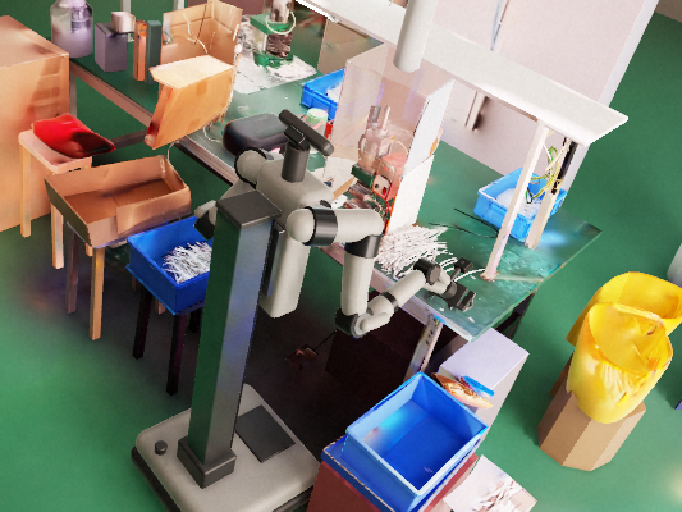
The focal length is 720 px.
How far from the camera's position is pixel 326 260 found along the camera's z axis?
3674 mm

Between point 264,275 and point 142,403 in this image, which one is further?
point 142,403

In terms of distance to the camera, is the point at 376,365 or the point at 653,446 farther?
the point at 653,446

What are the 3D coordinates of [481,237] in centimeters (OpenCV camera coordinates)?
(54.1, -7.1, 275.8)

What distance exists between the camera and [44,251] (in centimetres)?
328.1

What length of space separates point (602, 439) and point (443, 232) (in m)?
1.03

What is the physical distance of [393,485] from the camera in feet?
7.03

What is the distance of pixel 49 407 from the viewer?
263.0cm

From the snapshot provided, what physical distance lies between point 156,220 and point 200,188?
127.1 cm

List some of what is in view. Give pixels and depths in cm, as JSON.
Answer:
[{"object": "stool", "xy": [178, 338], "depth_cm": 262.1}, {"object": "blue crate", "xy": [428, 389], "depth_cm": 247.1}, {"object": "open carton box", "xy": [78, 204], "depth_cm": 265.9}, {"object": "tall translucent box", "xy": [411, 100], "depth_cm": 226.2}]

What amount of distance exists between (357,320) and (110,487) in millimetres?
1177

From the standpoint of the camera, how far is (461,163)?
3.21m

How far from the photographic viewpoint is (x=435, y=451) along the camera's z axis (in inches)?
93.44

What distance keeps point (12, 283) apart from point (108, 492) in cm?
113.6

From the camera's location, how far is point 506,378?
2555mm

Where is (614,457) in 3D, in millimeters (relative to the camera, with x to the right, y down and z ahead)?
(1154, 849, 3023)

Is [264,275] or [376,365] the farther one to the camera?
[376,365]

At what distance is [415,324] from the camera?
2893 mm
